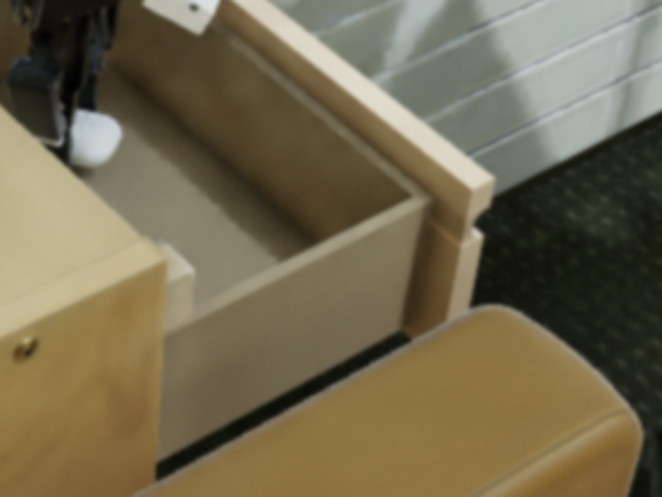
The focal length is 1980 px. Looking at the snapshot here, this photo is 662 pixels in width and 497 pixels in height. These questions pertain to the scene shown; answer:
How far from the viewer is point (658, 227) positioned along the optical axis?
2.106 m

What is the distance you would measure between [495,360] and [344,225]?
25.8 centimetres

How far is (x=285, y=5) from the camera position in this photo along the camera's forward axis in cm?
142.5

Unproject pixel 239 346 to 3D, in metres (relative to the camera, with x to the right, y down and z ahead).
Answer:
(-0.050, 0.054, 1.083)

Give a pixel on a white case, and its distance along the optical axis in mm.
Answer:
(99, 138), 1231 mm

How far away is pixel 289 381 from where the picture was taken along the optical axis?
44.92 inches

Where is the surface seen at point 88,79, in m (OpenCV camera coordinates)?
(-0.152, -0.106, 1.242)

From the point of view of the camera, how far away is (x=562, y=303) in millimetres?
2005

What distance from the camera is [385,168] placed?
1144mm

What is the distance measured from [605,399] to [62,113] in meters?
0.412

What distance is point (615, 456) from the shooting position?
0.948 metres

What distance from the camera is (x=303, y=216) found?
122.7cm

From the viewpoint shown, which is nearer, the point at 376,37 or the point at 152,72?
the point at 152,72

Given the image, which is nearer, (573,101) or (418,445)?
(418,445)

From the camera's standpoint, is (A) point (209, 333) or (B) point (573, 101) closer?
(A) point (209, 333)

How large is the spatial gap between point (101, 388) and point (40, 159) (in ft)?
0.393

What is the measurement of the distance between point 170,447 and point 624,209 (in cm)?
111.3

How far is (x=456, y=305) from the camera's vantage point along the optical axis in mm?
1167
